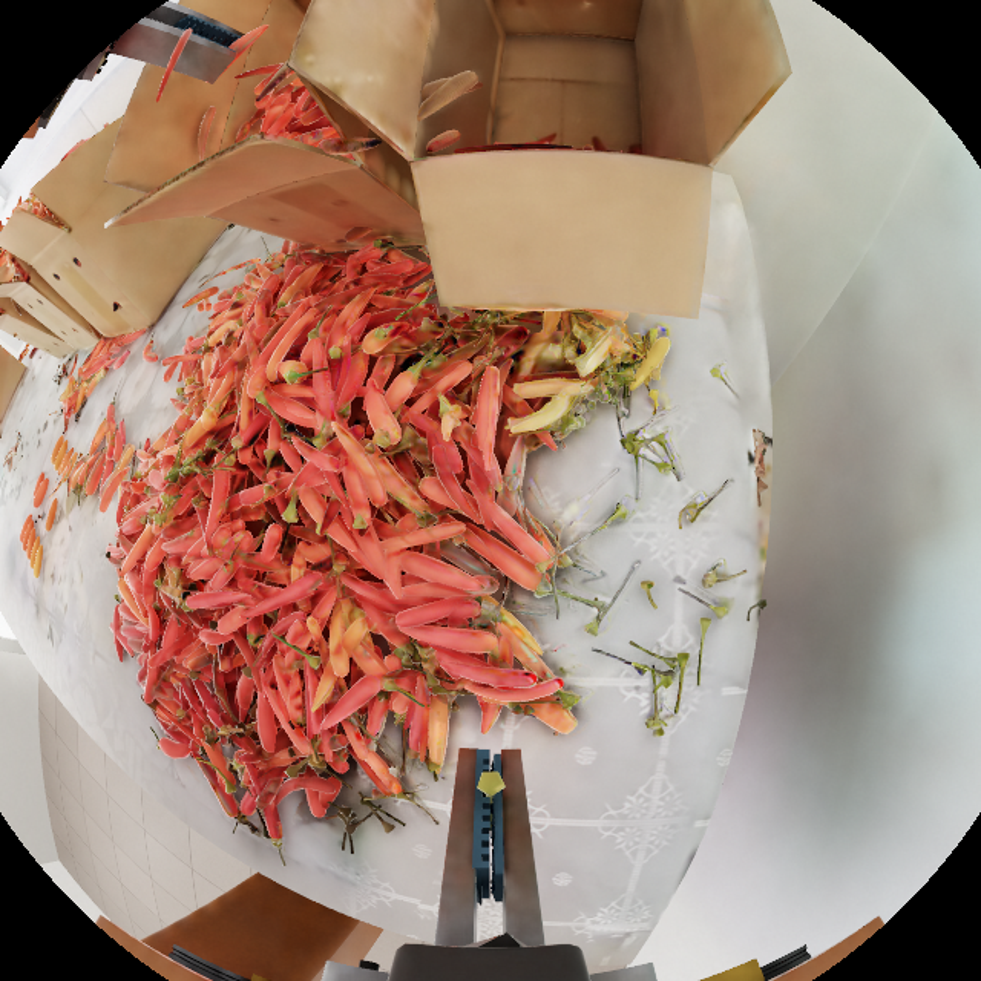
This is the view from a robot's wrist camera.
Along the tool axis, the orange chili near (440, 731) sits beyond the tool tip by 7.1 cm.
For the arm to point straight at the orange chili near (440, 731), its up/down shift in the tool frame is 5.6 cm down.
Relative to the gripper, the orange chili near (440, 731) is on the left.
